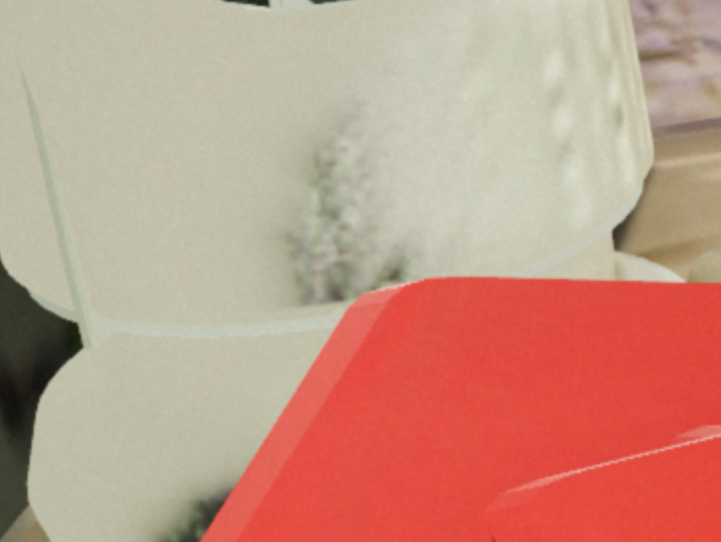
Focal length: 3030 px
**How far away from the viewer does pixel x=642, y=137 sit? Roughly is fine.**
Approximately 0.50 metres.

**What's the camera's distance to pixel x=401, y=86? Roughly is fine.**
Its depth is about 0.46 metres.

**Pixel x=597, y=420: less than 0.5 metres from camera?**
yes

**What distance is pixel x=184, y=56 from the camera at? Roughly is fine.**
Looks like 0.45 metres.

**Pixel x=642, y=137 is how far from pixel x=597, y=420? Roughly is fine.**
Straight line: 0.23 metres.

